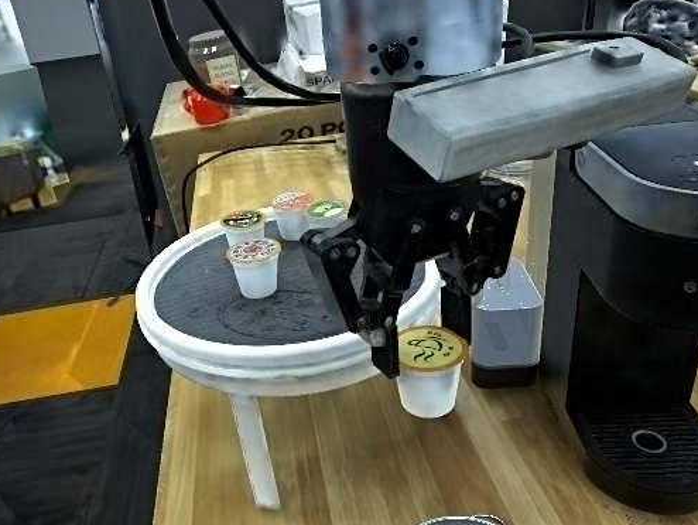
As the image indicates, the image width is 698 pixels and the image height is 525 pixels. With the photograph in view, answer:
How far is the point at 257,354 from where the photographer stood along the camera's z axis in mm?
465

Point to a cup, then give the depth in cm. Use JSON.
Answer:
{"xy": [433, 360], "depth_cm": 36.9}

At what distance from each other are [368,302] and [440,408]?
0.286 ft

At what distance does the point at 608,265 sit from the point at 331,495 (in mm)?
335

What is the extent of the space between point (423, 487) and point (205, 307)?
0.277 metres

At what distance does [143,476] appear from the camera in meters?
1.583

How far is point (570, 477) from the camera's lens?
0.598m

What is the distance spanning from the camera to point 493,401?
2.285 ft

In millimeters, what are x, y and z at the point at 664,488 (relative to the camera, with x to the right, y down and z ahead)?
(272, 196, 544)

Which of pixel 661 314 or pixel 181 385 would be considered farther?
pixel 181 385

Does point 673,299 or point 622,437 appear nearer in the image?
point 673,299

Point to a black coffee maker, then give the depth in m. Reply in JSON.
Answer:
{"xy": [626, 437], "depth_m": 0.599}

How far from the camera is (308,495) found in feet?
1.947

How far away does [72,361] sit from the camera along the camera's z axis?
206.5cm

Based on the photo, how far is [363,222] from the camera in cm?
31.7

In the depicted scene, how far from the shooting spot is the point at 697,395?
68.5cm

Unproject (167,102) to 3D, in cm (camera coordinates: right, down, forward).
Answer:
(-60.5, -52.9, 191.7)

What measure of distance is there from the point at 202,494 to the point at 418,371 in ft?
1.159
